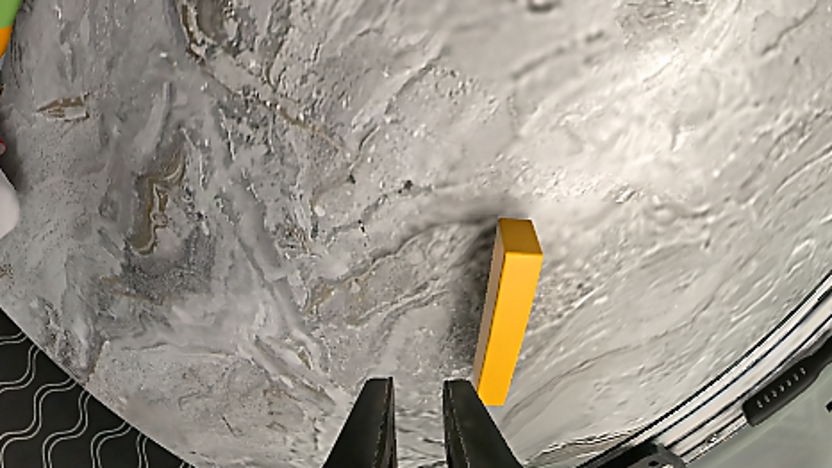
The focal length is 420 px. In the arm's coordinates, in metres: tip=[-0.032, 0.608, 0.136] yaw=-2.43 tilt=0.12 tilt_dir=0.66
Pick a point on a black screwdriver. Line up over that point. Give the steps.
Black screwdriver: pixel (804, 381)
Spot straight below the gripper: (433, 234)
Offset right in the image ≈ 0.261 m
Offset up in the image ≈ -0.114 m
Image right, in the arm's axes = (cos(yaw), sin(yaw)) = (cos(-2.43), sin(-2.43)) = (-0.757, -0.653)
Image up, in the arm's axes = (-sin(yaw), cos(yaw)) = (0.653, -0.757)
Move = offset right × image right + offset up × image up = 0.261 × (-0.757, -0.653) + (-0.114) × (0.653, -0.757) = (-0.272, -0.084) m
Goal = tip + move = (-0.032, 0.608) + (-0.272, -0.084) = (-0.304, 0.524) m
Length of the move = √((-0.272)² + (-0.084)²) = 0.285 m
Lined up to begin with (within 0.02 m)? 0.285 ≥ 0.02, so no
